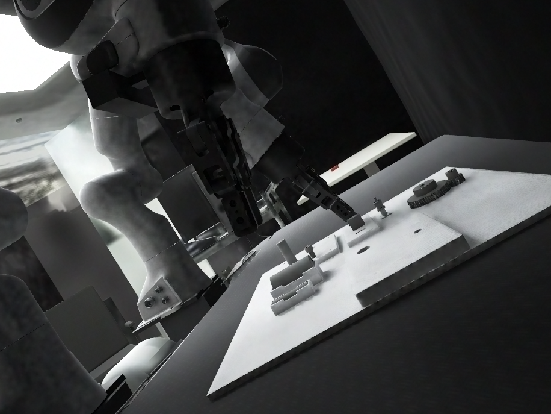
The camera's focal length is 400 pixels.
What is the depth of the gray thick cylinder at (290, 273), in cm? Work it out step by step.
Physical size ≈ 6.3 cm
Edge pixels: (271, 285), (313, 260)
Apparent size = √((313 − 271)² + (285 − 260)²) = 49 px
Distance from the camera = focal length × physical size ÷ apparent size = 400 × 6.3 ÷ 49 = 51.4 cm
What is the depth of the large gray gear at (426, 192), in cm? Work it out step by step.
Physical size ≈ 6.1 cm
Edge pixels: (407, 202), (448, 182)
Apparent size = √((448 − 407)² + (202 − 182)²) = 46 px
Distance from the camera = focal length × physical size ÷ apparent size = 400 × 6.1 ÷ 46 = 53.0 cm
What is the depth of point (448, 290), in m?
0.307
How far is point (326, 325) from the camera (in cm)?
36.1
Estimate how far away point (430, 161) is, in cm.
88.8
